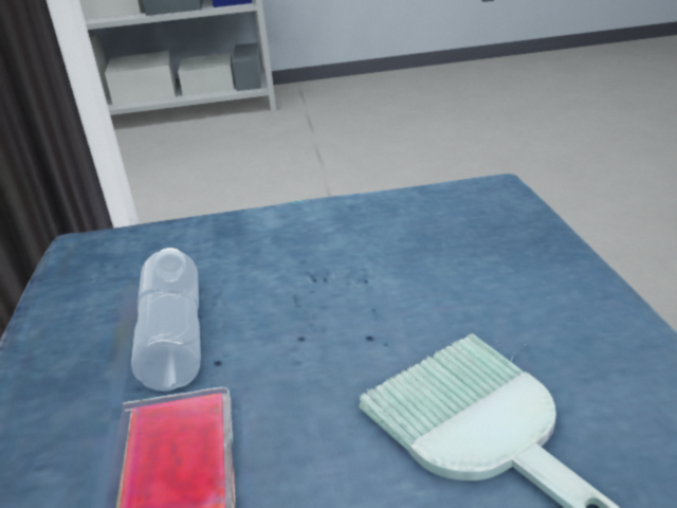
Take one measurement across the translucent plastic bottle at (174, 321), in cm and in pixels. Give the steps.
Physical size ≈ 5.2 cm
Edges: (137, 317), (198, 324)
Size in the image = sqrt((198 - 137)^2 + (324 - 317)^2) = 61 px
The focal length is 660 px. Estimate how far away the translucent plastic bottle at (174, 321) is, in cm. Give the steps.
Distance = focal length * physical size / size in the image = 660 * 5.2 / 61 = 56.3 cm
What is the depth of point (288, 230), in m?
0.777
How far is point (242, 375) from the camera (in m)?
0.562
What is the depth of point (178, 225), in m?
0.808
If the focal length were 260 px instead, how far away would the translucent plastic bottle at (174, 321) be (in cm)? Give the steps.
Distance = focal length * physical size / size in the image = 260 * 5.2 / 61 = 22.2 cm
